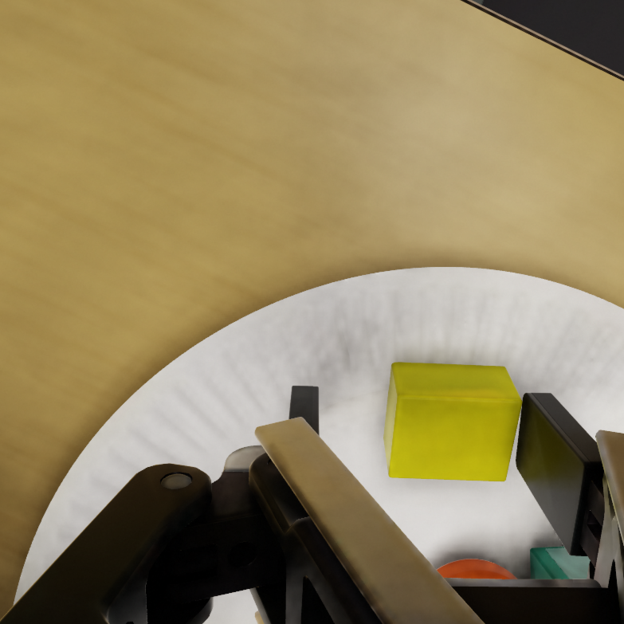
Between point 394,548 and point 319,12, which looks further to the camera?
point 319,12

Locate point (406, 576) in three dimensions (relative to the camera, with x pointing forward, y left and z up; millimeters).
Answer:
(79, -12, -32)

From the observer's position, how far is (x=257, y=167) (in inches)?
7.22

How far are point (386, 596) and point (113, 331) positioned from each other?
132mm

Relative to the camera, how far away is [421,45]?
181mm

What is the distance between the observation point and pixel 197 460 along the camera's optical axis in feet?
0.572

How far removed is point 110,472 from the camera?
17.0cm

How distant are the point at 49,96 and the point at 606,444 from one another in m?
0.167

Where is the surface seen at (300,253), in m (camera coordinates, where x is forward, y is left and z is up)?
(0.185, 0.003, 0.017)

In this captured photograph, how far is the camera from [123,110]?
0.182 metres

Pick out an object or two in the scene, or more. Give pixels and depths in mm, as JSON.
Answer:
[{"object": "yellow block", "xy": [451, 425], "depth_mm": 163}]

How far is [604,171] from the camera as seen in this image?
183 mm

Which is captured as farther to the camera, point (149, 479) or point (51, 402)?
point (51, 402)

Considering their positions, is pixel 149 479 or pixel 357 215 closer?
pixel 149 479

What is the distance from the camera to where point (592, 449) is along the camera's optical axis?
0.133 m

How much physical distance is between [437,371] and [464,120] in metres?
0.073

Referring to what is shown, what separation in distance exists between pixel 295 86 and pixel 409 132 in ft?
0.115

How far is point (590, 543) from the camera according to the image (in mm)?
127
